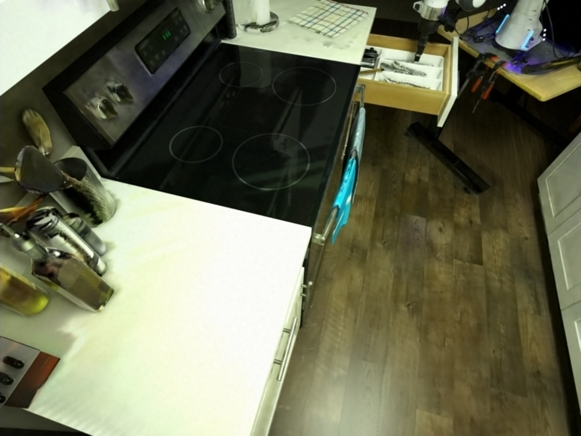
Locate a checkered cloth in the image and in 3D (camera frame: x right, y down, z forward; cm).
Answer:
(337,22), at (20.4, -85.0, 143.1)

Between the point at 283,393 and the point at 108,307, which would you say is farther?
the point at 283,393

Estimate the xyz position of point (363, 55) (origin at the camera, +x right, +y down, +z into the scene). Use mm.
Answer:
(339, -750, 1525)

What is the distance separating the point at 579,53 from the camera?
1.577 m

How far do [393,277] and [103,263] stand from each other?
4.596ft

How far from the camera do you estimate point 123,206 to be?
87.2 centimetres

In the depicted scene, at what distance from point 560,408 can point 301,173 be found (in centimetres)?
152.7

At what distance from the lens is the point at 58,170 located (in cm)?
70.8

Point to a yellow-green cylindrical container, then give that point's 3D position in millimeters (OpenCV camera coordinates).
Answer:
(28, 303), at (-536, 174, 675)

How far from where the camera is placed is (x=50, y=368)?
636 mm

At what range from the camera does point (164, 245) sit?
804 millimetres

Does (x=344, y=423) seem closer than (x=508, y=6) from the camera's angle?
Yes

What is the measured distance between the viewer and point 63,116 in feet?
2.499

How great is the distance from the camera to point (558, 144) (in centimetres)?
219.0

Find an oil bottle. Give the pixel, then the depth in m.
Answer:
[81, 284], 0.632 m

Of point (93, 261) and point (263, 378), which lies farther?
point (93, 261)

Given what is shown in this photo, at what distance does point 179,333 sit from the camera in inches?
26.99

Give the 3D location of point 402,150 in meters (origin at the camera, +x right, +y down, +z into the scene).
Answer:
(0.777, -0.469, 2.282)

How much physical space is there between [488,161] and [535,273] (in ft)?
2.694

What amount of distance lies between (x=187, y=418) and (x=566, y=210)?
6.304 ft
